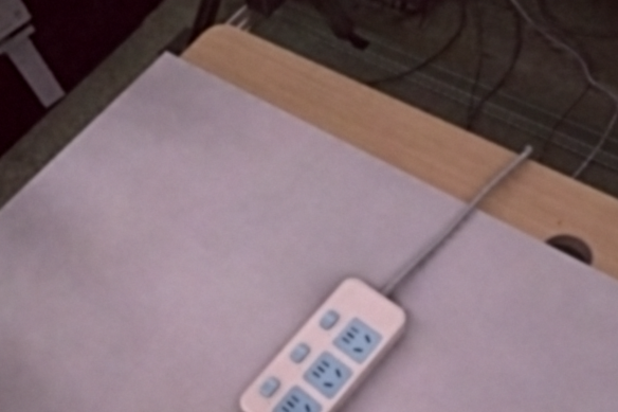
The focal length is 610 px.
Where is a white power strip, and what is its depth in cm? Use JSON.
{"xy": [333, 345], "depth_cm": 54.7}
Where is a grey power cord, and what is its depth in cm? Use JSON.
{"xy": [517, 160], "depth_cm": 62.7}
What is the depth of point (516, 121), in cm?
137.7
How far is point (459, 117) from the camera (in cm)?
143.7
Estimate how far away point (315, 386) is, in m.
0.53
